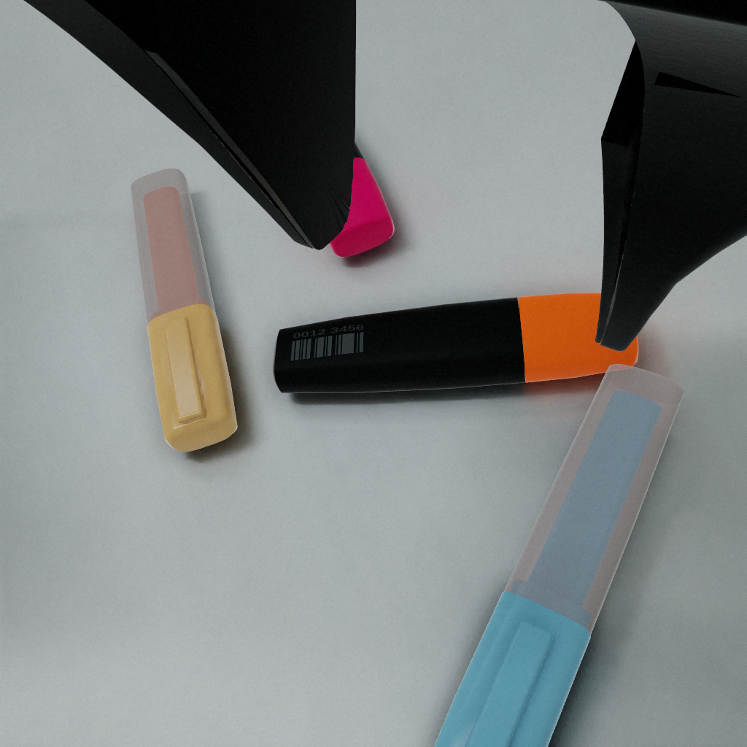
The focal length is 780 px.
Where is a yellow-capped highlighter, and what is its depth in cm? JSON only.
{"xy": [156, 198], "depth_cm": 27.8}
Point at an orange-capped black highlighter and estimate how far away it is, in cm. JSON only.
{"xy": [451, 329], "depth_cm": 22.2}
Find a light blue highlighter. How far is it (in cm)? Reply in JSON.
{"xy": [611, 439], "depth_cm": 19.7}
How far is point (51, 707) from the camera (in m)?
0.20
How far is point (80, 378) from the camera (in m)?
0.26
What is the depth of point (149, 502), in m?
0.23
